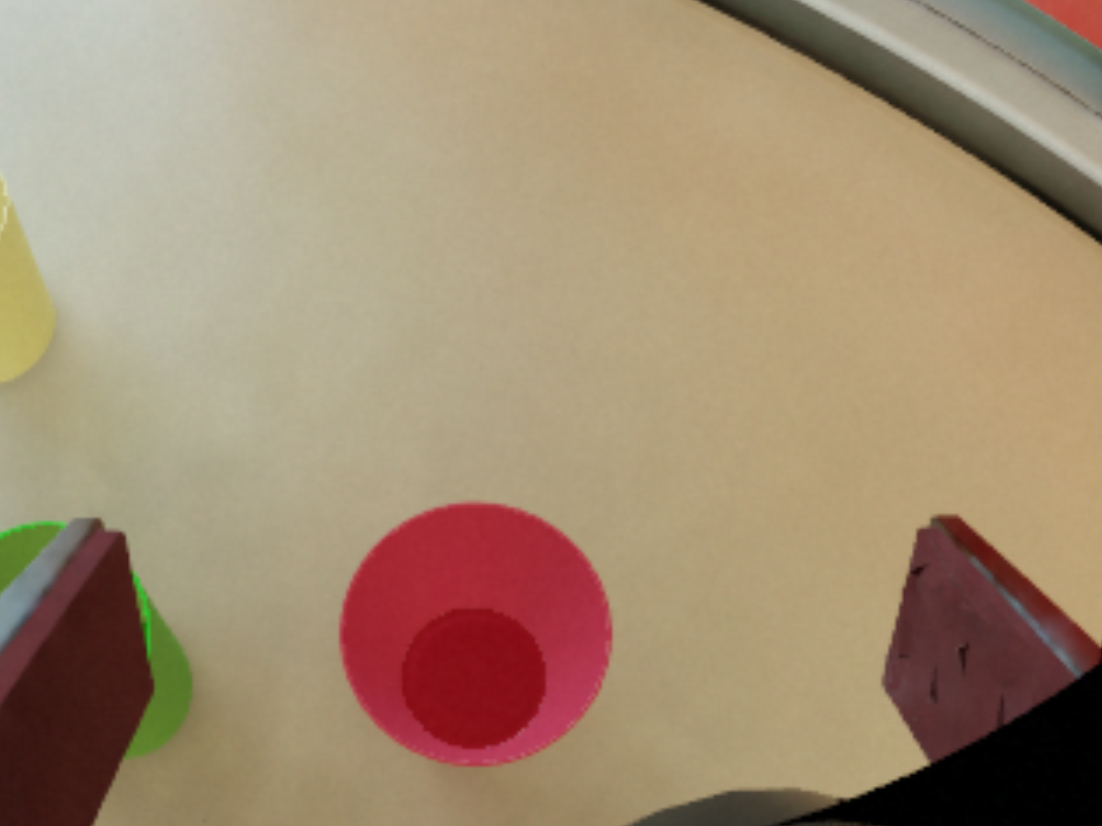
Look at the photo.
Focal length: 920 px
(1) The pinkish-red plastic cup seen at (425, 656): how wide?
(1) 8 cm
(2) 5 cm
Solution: (1) 8 cm
